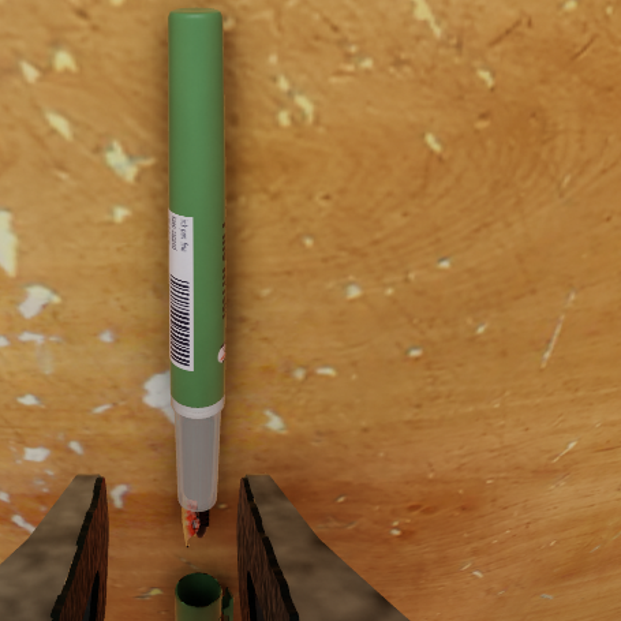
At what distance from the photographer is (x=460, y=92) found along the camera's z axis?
13.1 cm

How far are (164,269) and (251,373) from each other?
0.032 meters

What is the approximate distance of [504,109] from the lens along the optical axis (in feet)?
0.441

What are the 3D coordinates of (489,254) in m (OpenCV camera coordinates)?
(0.039, -0.011, 0.151)

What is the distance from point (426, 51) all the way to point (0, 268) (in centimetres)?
9.4

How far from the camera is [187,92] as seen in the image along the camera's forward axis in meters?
0.112

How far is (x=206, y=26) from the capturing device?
0.351ft

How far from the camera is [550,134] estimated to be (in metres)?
0.139

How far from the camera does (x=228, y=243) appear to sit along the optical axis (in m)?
0.139

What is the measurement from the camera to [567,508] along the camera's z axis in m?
0.205

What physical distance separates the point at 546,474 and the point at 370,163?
11.1 cm

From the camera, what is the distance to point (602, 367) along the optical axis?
0.176 metres

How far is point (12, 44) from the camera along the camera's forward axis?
0.111m

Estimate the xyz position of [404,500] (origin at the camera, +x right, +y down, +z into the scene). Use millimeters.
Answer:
(27, 51, 188)

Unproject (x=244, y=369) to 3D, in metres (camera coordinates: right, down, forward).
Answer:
(-0.014, 0.013, 0.156)
